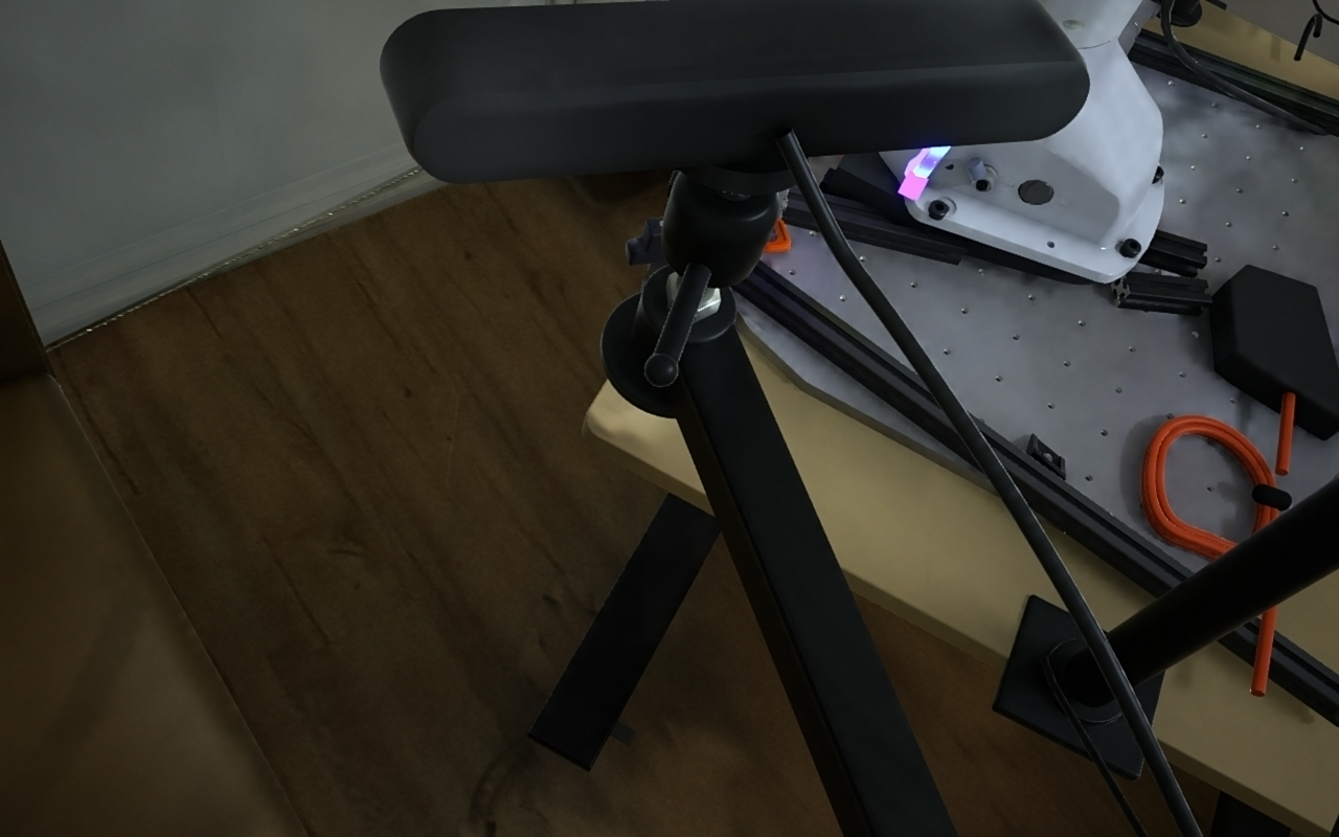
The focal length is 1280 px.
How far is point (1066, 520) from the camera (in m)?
0.824
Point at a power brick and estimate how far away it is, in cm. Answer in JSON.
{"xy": [1289, 322], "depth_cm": 91.4}
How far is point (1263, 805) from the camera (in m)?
0.786
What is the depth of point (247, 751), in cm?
95.8
